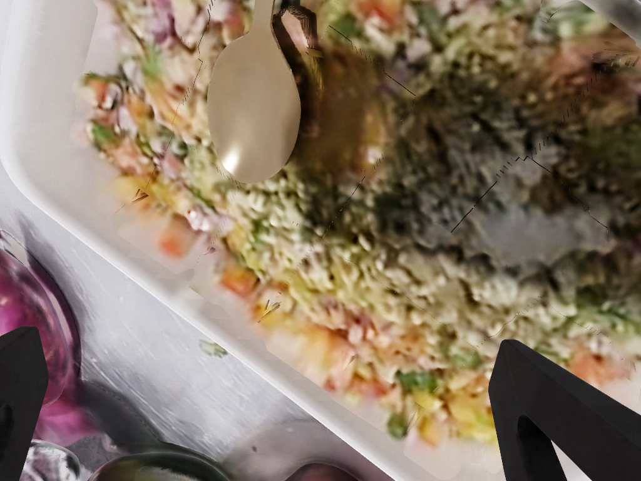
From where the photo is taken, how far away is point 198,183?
24.7 cm

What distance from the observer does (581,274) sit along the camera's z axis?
8.02 inches

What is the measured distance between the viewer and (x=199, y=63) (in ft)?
0.722

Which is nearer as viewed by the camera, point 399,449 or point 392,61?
point 392,61

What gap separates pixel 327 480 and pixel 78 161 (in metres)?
0.218

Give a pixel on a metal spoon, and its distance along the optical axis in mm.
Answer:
[258, 87], 212 mm

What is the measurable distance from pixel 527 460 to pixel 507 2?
142 mm

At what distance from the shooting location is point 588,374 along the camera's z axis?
0.746 feet

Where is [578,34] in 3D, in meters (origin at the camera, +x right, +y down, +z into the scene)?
(0.077, -0.062, 0.173)

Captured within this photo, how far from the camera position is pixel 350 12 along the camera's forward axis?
0.191m

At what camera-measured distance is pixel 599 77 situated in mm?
182

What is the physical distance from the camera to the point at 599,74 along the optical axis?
0.596 feet

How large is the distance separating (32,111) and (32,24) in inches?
1.61

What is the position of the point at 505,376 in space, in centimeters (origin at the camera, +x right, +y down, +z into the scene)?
(3.6, 2.6, 11.1)

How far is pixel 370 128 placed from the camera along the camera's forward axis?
0.207 m

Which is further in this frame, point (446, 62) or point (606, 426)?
point (446, 62)

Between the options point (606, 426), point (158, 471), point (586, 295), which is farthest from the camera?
point (158, 471)

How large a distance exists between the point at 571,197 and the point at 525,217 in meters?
0.016
